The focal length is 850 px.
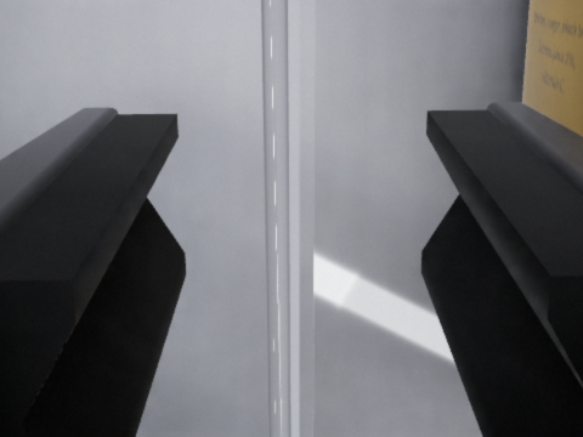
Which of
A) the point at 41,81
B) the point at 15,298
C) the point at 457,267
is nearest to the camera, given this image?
the point at 15,298

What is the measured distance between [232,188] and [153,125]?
0.255ft

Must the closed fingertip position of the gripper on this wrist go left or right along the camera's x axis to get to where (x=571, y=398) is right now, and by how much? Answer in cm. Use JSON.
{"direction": "right", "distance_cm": 1.9}

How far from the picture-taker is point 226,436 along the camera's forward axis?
19.6cm

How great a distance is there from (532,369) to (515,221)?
1.4cm

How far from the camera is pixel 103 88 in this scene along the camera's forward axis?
0.171m

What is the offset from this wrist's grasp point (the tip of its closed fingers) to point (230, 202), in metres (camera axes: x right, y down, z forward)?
(-0.014, -0.001, 0.069)

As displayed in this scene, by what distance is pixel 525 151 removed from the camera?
3.38 inches

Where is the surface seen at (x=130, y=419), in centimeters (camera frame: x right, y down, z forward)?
(-1.4, 1.7, 7.4)

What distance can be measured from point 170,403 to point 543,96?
10.5 centimetres

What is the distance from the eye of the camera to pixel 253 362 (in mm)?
190

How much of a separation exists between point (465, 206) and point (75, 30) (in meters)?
0.096

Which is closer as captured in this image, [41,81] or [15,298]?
[15,298]

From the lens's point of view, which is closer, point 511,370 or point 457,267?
point 511,370

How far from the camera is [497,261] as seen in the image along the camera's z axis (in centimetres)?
8.8

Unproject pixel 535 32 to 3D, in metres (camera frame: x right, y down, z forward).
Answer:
(0.043, -0.033, 0.151)

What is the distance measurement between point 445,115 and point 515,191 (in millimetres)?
31

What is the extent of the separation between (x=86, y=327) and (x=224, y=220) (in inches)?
4.11

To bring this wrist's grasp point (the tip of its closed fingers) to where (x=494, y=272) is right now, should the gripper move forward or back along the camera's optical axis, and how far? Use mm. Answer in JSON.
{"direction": "back", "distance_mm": 22}

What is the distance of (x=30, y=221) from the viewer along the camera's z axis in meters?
0.067

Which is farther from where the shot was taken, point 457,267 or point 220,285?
point 220,285

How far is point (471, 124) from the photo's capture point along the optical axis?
9.8 cm

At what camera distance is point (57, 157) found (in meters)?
0.083

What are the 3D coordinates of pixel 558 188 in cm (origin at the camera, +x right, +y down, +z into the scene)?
(2.3, -0.3, 7.3)

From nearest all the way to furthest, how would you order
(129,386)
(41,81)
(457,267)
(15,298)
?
(15,298) → (129,386) → (457,267) → (41,81)

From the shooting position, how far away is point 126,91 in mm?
171

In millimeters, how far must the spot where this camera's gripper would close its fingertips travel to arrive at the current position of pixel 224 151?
68
